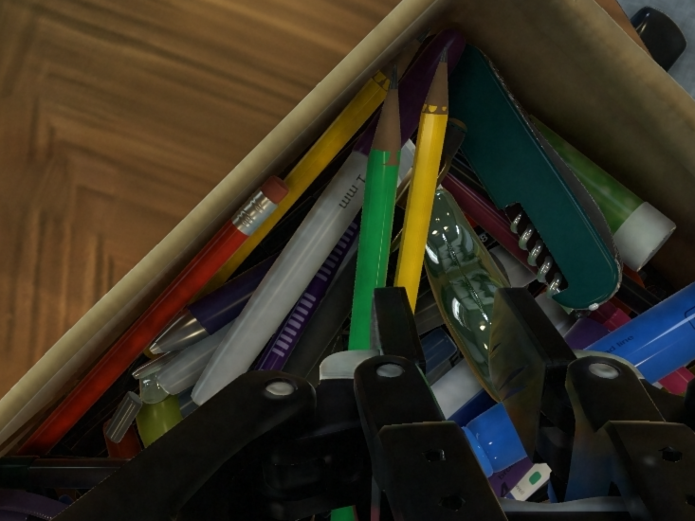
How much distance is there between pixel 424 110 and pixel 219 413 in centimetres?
11.3

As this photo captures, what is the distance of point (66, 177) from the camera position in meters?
0.273

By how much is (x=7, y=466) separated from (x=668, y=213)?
222mm

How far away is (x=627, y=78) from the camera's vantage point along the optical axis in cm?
17.6

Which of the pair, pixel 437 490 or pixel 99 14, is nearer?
pixel 437 490

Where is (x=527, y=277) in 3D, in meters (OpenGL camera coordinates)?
(0.059, -0.005, -0.243)

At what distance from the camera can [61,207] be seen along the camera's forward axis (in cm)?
27.4

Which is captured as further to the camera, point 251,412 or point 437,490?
point 251,412

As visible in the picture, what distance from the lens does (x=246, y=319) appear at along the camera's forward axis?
21.4 centimetres

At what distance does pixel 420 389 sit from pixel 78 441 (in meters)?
0.195

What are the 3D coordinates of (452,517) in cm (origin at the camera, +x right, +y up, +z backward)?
(1.2, -2.9, -8.3)

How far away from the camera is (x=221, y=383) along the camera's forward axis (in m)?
0.212

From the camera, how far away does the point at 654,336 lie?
8.04 inches

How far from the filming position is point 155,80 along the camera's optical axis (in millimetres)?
269

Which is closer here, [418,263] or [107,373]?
[418,263]

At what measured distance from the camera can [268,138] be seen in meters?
0.168

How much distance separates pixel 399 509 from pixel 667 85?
0.412 feet
